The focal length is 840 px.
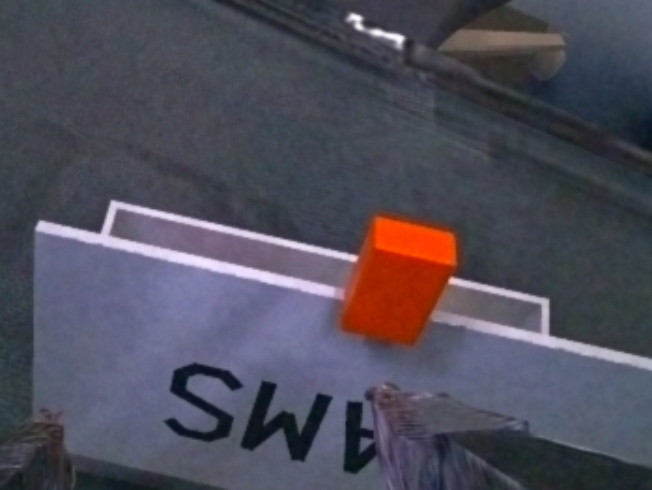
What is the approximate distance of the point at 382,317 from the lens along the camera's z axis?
0.191m

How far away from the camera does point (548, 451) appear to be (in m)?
0.111

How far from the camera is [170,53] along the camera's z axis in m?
0.388

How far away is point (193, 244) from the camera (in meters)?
0.314

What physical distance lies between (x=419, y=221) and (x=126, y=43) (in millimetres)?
157

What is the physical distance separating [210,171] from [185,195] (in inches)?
0.66

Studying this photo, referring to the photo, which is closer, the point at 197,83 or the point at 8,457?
the point at 8,457

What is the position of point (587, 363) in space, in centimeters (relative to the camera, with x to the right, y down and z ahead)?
(6.1, 2.8, 20.8)

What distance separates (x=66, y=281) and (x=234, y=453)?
77 millimetres

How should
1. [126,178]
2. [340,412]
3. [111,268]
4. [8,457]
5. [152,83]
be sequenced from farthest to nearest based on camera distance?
[152,83] → [126,178] → [340,412] → [111,268] → [8,457]

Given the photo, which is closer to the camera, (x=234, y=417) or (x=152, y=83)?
(x=234, y=417)

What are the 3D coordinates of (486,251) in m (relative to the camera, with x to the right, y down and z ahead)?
(0.067, 0.003, 0.372)

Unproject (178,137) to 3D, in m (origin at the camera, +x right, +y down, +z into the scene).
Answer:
(-0.065, -0.047, 0.366)

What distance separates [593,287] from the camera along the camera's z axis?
1.229ft

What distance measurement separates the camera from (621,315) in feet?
1.216

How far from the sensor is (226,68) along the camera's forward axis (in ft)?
1.283

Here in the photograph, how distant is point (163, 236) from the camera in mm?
312

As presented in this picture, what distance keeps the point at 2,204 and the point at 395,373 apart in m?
0.195

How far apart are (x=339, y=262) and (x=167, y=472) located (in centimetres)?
10.2

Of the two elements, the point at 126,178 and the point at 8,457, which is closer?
the point at 8,457

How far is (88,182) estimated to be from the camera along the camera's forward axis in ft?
1.131

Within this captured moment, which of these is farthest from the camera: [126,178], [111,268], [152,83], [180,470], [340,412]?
[152,83]

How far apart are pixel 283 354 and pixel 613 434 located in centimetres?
8.7
